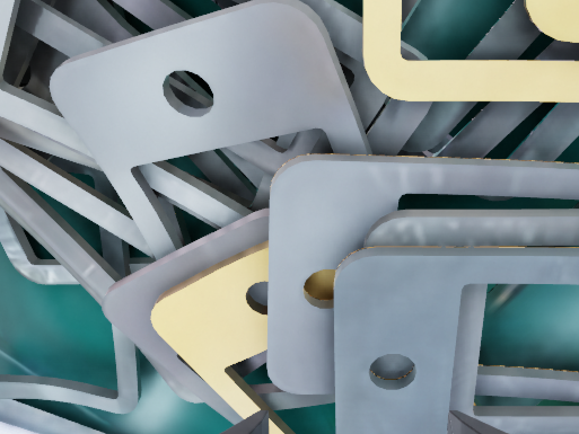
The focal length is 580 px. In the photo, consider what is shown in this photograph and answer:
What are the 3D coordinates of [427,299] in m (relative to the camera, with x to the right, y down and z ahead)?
(0.045, 0.027, 0.187)

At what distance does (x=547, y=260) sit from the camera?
17.5cm

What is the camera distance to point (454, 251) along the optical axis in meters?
0.18

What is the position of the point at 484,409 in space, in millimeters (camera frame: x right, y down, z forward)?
(75, 74, 220)

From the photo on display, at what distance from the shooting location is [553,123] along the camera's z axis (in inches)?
7.20

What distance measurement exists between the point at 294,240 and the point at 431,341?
0.191 ft

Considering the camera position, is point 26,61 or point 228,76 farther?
point 26,61

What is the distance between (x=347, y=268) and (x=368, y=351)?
0.04 metres

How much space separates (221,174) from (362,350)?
3.59 inches

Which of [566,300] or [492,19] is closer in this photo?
[492,19]

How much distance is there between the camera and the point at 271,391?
10.22 inches

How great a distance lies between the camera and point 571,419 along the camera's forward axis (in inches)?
8.46

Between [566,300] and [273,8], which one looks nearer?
[273,8]

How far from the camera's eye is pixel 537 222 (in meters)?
0.18

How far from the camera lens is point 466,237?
0.18 m

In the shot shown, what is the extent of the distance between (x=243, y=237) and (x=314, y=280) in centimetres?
3.0

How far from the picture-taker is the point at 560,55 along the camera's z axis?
168 millimetres
